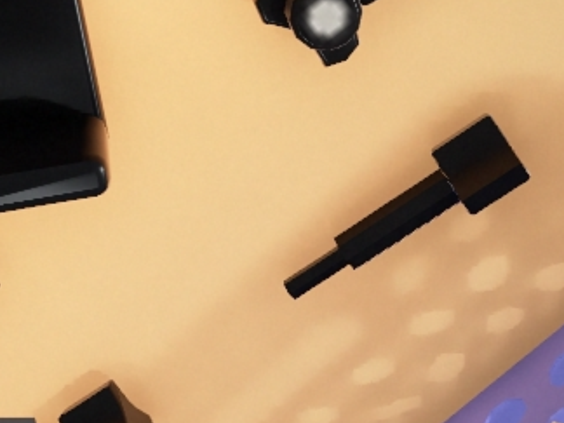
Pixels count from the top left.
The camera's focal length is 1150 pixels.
Camera-wise, the black phone clip @ [23, 44] or the surface at [535, 382], which is closer? Reply in plain English.
The black phone clip @ [23, 44], it seems.
Depth reading at the surface at [89, 42]? Roughly is fine. Reply in plain English.
The camera is 7 inches from the surface at [89, 42].
Estimate depth: the surface at [28, 114]. Roughly is fine. Reply in plain English.
Estimated at 7 inches.
Could you estimate how far the surface at [60, 416] is from the camera? Roughly is fine. Reply in plain English.
Its depth is about 8 inches.
Camera-to-surface at [408, 211] range? Roughly is fine. Reply in plain English.
Maybe 8 inches.
How much distance separates the camera from the surface at [415, 185]? Roughly is fine. Reply in plain English.
The camera is 8 inches from the surface at [415, 185].
